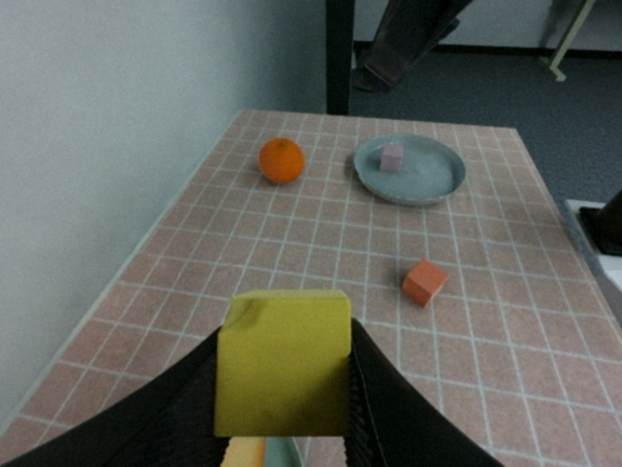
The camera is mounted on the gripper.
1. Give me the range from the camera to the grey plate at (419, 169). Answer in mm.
From where the picture was taken, the grey plate at (419, 169) is about 460 mm away.
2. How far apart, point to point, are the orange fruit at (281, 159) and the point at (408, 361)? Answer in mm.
The orange fruit at (281, 159) and the point at (408, 361) sit about 318 mm from each other.
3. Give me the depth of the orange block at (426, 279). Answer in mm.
The z-distance from the camera to the orange block at (426, 279) is 291 mm.
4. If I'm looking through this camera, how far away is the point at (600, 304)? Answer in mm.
From where the picture was taken, the point at (600, 304) is about 295 mm away.
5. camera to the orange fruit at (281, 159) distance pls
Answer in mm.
The photo places the orange fruit at (281, 159) at a depth of 419 mm.
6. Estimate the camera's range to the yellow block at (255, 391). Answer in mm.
The yellow block at (255, 391) lies at roughly 69 mm from the camera.
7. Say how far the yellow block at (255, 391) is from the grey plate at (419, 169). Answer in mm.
The distance of the yellow block at (255, 391) from the grey plate at (419, 169) is about 466 mm.
